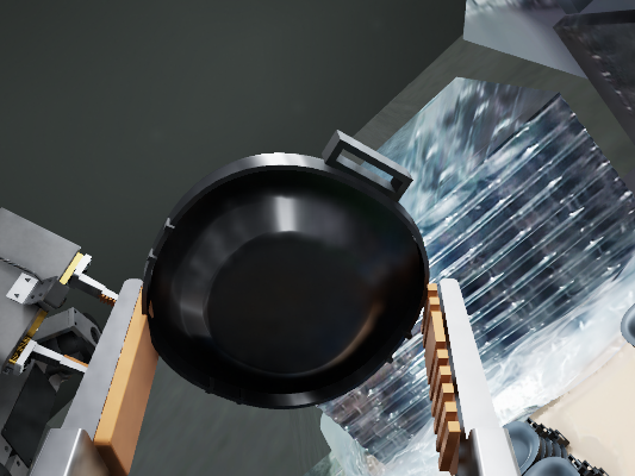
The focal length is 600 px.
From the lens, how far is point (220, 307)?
0.419 ft

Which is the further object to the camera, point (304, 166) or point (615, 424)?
point (615, 424)

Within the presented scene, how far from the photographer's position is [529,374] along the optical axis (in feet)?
2.04

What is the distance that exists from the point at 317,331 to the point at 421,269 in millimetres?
27

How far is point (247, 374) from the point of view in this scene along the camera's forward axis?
145mm

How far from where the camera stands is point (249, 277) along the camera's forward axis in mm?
125

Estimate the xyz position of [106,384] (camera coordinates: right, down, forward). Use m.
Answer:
(-0.041, 0.028, 0.118)

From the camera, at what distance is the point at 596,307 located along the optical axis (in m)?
0.61

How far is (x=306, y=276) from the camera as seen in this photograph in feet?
0.41

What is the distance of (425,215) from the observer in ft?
1.93

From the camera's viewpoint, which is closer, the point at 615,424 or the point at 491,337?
the point at 615,424

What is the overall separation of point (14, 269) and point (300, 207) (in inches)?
21.39

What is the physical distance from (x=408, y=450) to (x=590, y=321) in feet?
0.81

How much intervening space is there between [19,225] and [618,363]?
606mm

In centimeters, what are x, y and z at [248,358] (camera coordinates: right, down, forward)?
(-1.5, 2.7, 13.4)

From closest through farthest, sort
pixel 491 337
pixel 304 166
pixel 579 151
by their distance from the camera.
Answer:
1. pixel 304 166
2. pixel 579 151
3. pixel 491 337

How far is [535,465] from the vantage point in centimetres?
52.7
